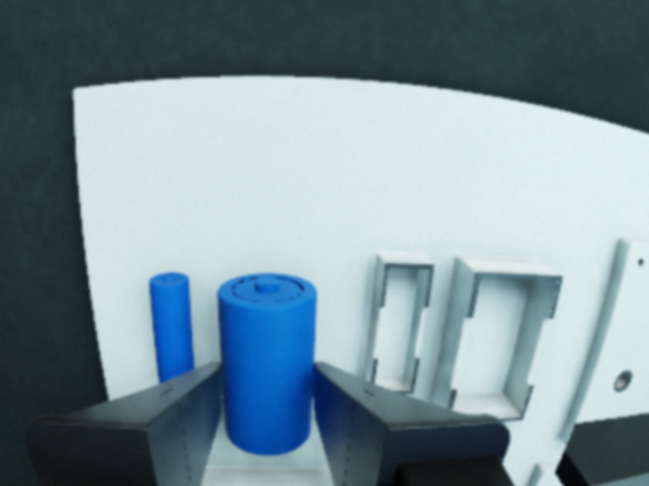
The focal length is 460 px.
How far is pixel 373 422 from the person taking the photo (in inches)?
3.48

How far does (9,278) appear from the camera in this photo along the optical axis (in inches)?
6.36

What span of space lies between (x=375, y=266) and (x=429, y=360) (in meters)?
0.049

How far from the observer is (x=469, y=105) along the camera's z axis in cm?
16.0

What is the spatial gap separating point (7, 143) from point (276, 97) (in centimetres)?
10.7

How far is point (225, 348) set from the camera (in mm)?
143

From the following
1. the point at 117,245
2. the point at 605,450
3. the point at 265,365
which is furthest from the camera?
the point at 117,245

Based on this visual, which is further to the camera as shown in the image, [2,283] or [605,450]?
[2,283]

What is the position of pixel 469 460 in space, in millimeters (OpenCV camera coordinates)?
(31, 44, 85)

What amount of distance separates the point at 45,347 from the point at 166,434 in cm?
12.3

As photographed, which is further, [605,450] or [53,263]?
[53,263]

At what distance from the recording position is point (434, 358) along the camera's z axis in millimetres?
186

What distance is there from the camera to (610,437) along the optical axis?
0.077 m

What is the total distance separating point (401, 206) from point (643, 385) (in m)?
0.168

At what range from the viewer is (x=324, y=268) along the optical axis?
17.0 cm

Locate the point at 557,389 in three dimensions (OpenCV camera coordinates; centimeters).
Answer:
(11.8, 6.7, 20.0)

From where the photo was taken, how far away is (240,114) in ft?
0.499
